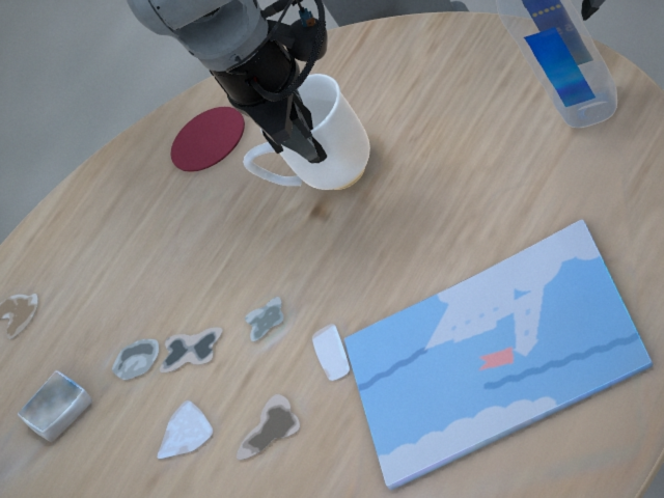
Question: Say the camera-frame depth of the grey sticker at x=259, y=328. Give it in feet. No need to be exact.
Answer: Around 7 ft

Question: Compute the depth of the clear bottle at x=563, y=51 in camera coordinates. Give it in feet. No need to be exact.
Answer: Around 7 ft

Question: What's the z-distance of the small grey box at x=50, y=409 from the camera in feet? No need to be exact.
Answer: Around 7 ft

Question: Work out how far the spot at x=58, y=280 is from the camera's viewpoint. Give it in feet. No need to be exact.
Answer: Around 8 ft

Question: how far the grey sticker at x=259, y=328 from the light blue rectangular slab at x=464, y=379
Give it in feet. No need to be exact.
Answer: Around 1 ft

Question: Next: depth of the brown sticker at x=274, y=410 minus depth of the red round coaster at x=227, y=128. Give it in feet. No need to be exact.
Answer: Around -1 ft

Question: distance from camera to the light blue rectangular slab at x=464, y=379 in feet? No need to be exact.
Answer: Around 7 ft

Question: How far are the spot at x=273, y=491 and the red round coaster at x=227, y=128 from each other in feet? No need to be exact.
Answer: Around 2 ft

